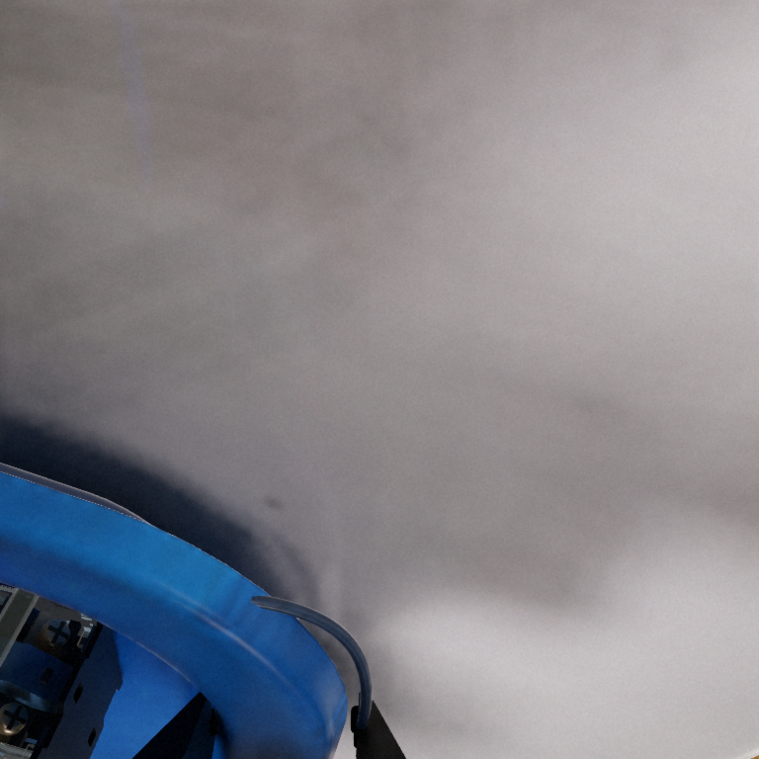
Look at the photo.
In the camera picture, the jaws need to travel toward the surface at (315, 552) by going up.
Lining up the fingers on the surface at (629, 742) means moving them 56 mm to the right and 15 mm down.
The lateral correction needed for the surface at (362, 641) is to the right.
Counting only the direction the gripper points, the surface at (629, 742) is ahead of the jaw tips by 6 mm.
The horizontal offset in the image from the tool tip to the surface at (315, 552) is 5 mm to the right.
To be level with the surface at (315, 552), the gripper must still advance 10 mm.
